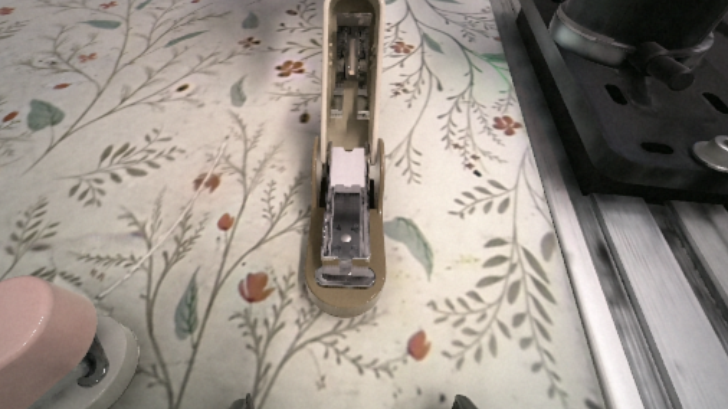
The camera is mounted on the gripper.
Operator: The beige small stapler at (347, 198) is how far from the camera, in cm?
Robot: Somewhere near 12.4 cm.
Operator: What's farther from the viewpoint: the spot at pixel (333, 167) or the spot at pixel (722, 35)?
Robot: The spot at pixel (722, 35).
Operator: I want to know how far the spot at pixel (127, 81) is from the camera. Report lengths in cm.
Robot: The camera is 18.8 cm from the spot at pixel (127, 81).
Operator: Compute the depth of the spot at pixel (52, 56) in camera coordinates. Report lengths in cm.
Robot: About 20.1 cm.
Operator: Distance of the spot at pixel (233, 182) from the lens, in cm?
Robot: It's 14.5 cm away.
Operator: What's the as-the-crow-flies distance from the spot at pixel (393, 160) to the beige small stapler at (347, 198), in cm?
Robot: Close to 4.4 cm.
